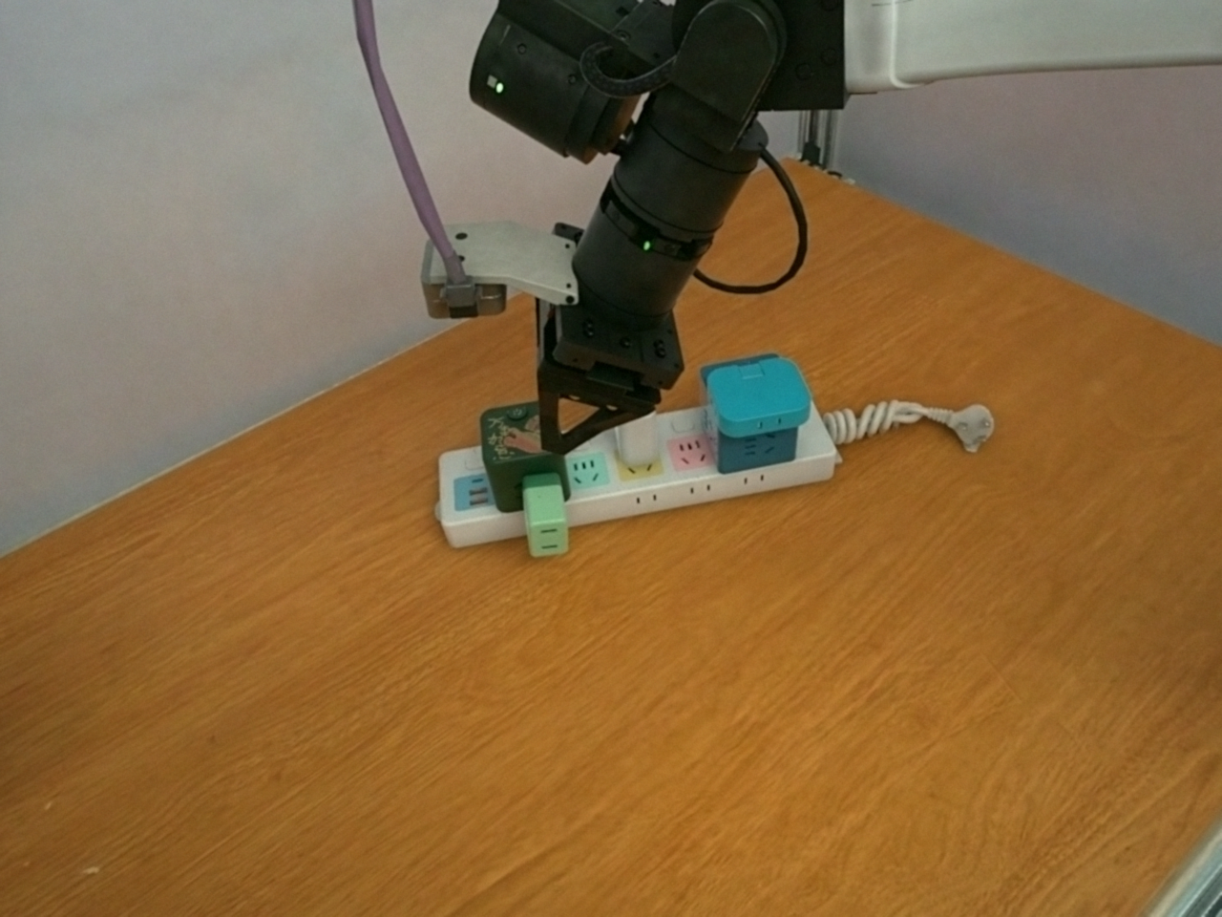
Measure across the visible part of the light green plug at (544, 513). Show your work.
Real span ≈ 5.7 cm
Endpoints: (540, 473), (550, 554)
Apparent span = √((550 − 540)² + (554 − 473)²) = 82 px
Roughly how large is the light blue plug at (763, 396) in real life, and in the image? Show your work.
Real span ≈ 6.7 cm
Endpoints: (710, 406), (807, 388)
Apparent span = √((807 − 710)² + (406 − 388)²) = 99 px
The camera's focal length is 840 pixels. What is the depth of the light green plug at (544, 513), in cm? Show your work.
Depth = focal length × real span ÷ apparent span = 840 × 5.7 ÷ 82 = 58.4 cm
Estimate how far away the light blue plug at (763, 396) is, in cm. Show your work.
Depth = focal length × real span ÷ apparent span = 840 × 6.7 ÷ 99 = 56.8 cm
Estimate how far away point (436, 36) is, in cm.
69.3
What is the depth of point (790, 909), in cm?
45.0
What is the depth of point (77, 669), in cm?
59.7
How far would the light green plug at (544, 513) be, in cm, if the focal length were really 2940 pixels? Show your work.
Depth = focal length × real span ÷ apparent span = 2940 × 5.7 ÷ 82 = 204.4 cm
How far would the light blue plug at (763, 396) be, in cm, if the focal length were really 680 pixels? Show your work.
Depth = focal length × real span ÷ apparent span = 680 × 6.7 ÷ 99 = 46.0 cm
